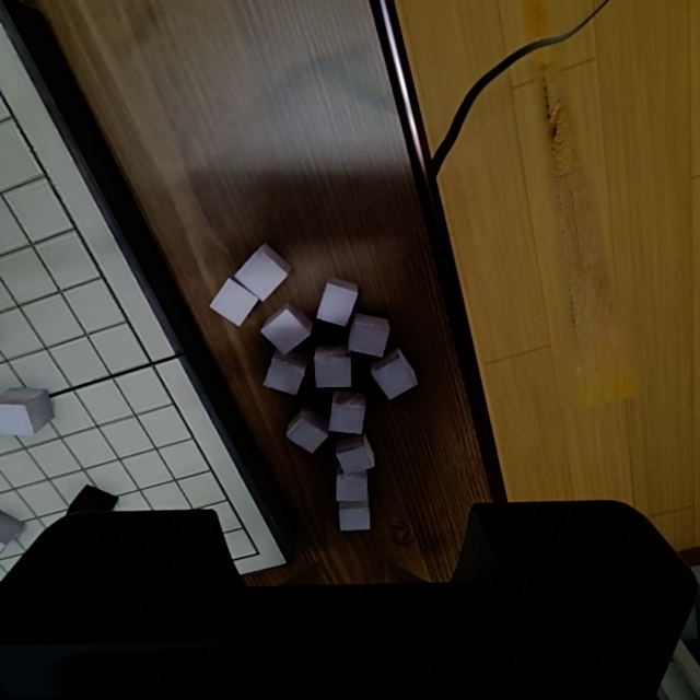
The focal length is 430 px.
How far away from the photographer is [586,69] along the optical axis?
2.466ft

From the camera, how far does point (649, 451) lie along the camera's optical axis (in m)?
1.08

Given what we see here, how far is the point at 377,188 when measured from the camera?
0.416 ft

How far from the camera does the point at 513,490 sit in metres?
1.13

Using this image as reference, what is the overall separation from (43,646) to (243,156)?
11.9 centimetres

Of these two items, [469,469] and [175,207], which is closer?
[175,207]

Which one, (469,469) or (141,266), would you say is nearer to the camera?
(141,266)

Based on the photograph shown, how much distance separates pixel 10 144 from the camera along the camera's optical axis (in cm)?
10.8

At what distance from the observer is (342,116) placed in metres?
0.12

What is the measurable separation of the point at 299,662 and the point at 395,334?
0.12 m

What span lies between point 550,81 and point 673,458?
3.078 feet

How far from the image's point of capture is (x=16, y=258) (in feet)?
0.39

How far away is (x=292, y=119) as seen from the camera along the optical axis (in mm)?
120

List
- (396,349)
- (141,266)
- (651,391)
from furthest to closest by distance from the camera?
(651,391) → (396,349) → (141,266)

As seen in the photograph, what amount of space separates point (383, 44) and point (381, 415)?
0.11m

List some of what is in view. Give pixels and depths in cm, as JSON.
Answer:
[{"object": "white block", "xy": [286, 329], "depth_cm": 13.4}]

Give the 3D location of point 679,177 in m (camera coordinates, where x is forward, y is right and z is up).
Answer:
(0.822, 0.630, 0.329)

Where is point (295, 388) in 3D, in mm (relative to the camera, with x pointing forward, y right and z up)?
(142, -18, -13)
